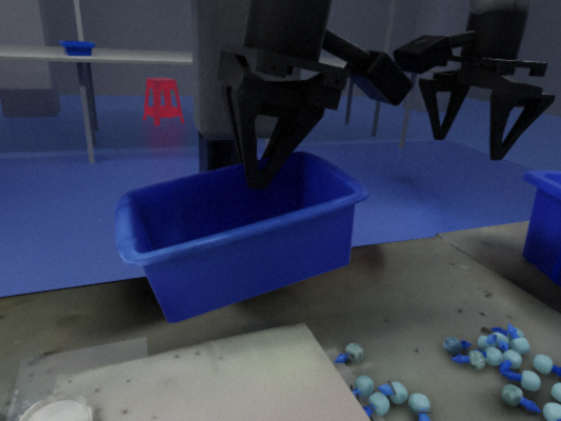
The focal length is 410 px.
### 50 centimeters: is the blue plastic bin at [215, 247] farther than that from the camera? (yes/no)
no

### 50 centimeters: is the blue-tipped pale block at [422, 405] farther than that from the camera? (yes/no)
no

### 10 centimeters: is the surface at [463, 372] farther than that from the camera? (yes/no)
yes

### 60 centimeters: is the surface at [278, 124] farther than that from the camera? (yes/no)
no

